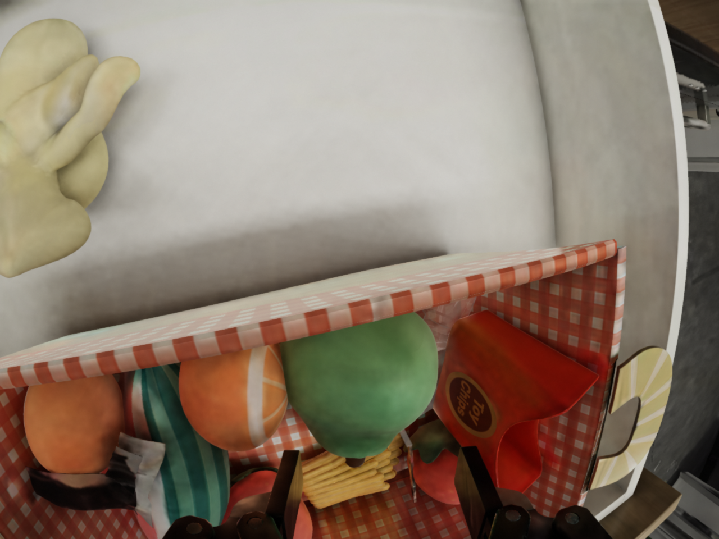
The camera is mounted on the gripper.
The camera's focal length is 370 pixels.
Could you estimate how far the red container near (x=497, y=402) is from the camera? Use mm. Number only.
Answer:
142
How far would I have to move to get from the spot at (x=397, y=131) to the red container near (x=497, y=402) in a straight line? Use mm. Number only.
Answer:
138
Distance to the spot at (x=241, y=18) exceeds distance to the spot at (x=144, y=501) by how much? Use mm. Number only.
Answer:
24
Is the spot at (x=308, y=393) more than 200 mm from where the picture was taken? (yes/no)
Answer:
no
Tell me the distance from the viewpoint to the spot at (x=397, y=131). Use mm. Number only.
Answer:
183
Please compute the straight-line distance between the spot at (x=153, y=338) and the spot at (x=102, y=478). Use mm. Number only.
Answer:
90
